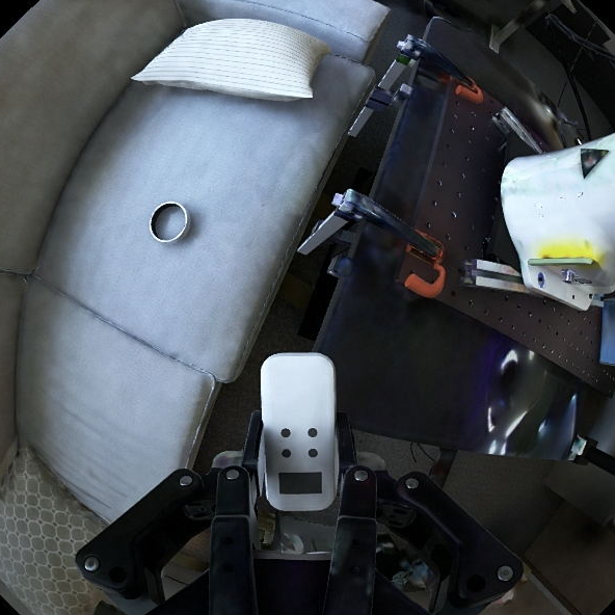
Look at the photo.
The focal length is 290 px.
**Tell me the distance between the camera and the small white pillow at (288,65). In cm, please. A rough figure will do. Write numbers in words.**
forty-two centimetres

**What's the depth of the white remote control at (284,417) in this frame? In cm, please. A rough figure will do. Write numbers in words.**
twelve centimetres

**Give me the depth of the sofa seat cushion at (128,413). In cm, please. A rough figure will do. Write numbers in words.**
fifty-four centimetres

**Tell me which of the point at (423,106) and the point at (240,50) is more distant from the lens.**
the point at (240,50)

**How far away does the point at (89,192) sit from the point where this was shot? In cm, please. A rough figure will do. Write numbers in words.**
fifty-two centimetres

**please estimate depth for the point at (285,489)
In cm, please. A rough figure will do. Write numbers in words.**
eleven centimetres

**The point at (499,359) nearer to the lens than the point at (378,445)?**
yes

